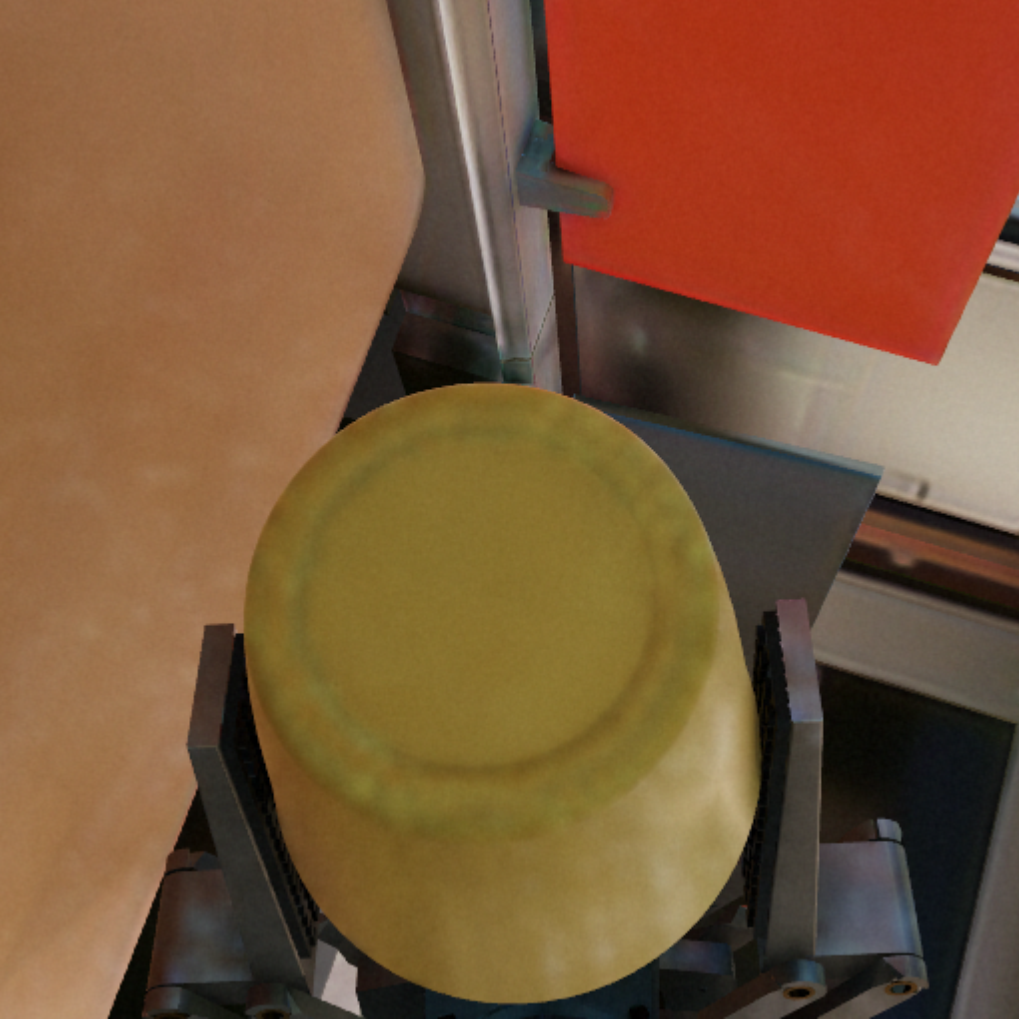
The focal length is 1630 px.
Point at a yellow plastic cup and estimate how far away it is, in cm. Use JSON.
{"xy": [490, 558], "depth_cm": 18.1}
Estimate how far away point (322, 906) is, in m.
0.243
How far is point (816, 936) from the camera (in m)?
0.296
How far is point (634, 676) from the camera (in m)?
0.176
